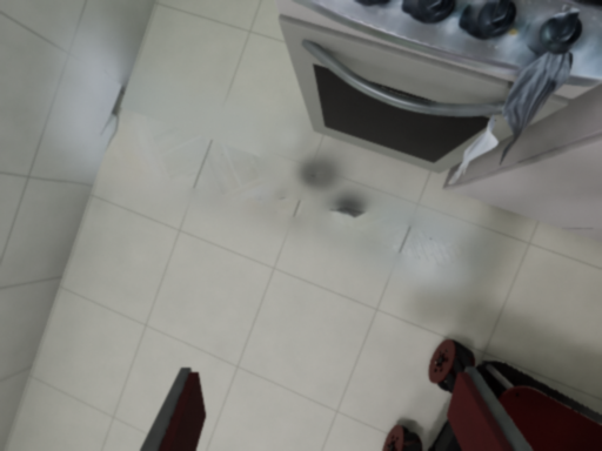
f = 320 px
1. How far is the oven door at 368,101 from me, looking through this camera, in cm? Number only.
76
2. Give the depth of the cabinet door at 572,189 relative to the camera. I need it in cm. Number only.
71
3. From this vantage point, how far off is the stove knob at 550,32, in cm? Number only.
40
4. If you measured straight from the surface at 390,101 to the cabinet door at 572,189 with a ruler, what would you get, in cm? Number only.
49
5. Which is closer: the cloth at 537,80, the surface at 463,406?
surface at 463,406
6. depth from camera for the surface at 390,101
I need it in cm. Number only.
58
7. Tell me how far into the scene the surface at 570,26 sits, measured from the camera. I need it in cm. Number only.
38
